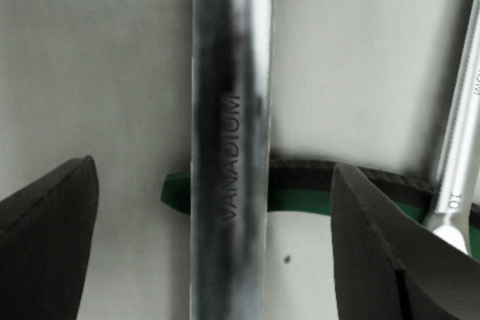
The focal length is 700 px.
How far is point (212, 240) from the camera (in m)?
0.176
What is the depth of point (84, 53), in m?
0.183
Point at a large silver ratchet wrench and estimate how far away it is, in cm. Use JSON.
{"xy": [217, 235], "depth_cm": 17.5}
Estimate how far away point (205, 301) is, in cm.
18.1
